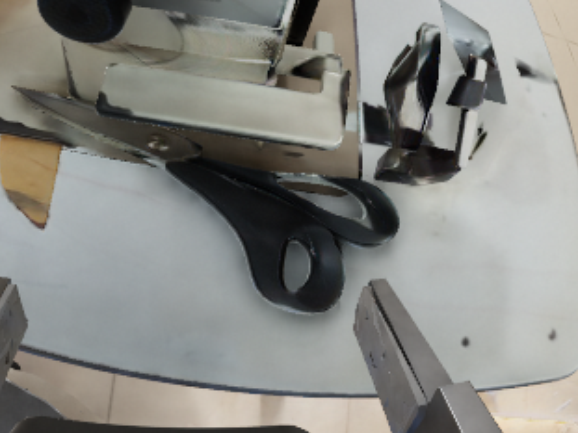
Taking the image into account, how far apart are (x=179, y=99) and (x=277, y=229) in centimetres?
7.4

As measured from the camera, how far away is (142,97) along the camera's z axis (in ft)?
0.551

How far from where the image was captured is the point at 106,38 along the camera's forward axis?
0.153m

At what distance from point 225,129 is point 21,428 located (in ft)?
0.506

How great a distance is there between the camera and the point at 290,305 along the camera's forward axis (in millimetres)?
199

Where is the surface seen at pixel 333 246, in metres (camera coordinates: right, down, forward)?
(0.021, 0.014, 0.211)

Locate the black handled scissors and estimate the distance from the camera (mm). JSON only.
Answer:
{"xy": [264, 231], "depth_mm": 206}

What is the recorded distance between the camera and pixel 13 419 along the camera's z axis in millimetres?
504

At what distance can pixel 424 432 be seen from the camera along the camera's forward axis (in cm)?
8.0

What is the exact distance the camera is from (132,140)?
20.9 cm

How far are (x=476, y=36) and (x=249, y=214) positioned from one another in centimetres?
17.3

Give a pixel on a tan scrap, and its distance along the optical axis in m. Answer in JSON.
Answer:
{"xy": [26, 157], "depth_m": 0.197}

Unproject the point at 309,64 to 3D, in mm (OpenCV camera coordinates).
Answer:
(10, -67, 192)

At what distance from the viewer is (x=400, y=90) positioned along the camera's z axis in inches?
8.58

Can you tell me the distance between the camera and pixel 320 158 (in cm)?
23.5

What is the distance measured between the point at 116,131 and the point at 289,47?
95 millimetres
